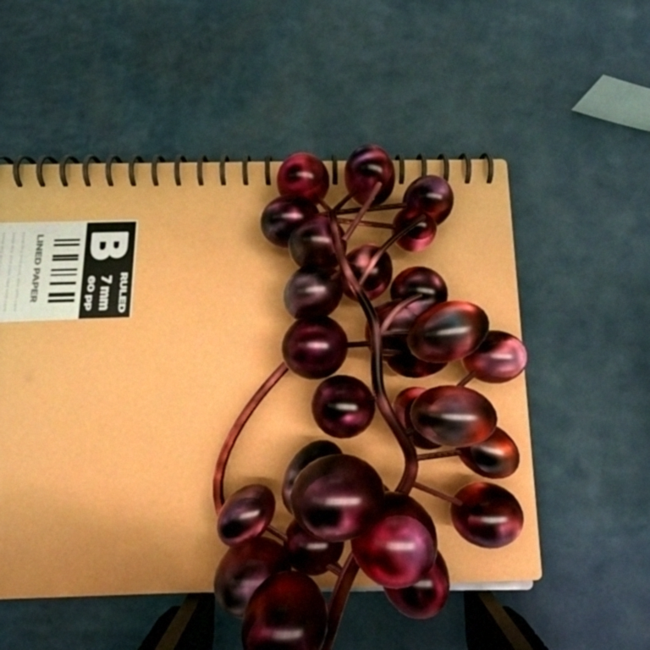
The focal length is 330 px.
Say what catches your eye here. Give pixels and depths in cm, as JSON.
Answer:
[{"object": "small pale strip", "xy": [624, 107], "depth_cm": 13.3}]

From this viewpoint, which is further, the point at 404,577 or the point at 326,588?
the point at 326,588

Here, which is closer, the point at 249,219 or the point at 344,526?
the point at 344,526

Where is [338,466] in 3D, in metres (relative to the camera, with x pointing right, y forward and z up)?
(0.003, 0.081, -0.035)

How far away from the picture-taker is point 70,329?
11.7 centimetres

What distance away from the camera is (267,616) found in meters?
0.076

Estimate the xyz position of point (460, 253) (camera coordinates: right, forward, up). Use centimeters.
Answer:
(5.1, 12.3, 2.7)

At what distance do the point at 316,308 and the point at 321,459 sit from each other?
42mm

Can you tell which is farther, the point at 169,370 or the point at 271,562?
the point at 169,370

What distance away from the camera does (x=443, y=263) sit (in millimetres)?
122

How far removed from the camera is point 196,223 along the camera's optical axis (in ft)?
0.404

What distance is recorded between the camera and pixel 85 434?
4.42 inches

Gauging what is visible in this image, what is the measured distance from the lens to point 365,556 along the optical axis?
78 millimetres

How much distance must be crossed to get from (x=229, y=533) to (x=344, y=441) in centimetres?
4.3

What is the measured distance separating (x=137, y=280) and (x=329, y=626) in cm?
12.3

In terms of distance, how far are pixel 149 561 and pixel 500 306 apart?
14.7 centimetres

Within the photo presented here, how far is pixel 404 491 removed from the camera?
0.091 meters

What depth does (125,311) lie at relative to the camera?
11.8 centimetres
